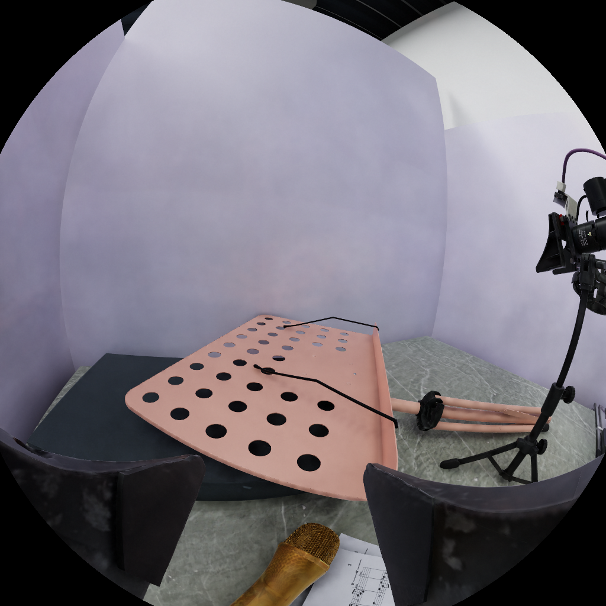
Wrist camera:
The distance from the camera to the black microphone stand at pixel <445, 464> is 8.8 inches.
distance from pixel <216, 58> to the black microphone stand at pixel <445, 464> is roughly 37.6 inches
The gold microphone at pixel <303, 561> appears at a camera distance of 3.8 inches.
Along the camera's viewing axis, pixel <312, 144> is 19.6 inches out.
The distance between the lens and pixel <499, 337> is 22.8 inches.
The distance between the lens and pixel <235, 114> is 15.9 inches.
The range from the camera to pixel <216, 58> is 12.9 inches.
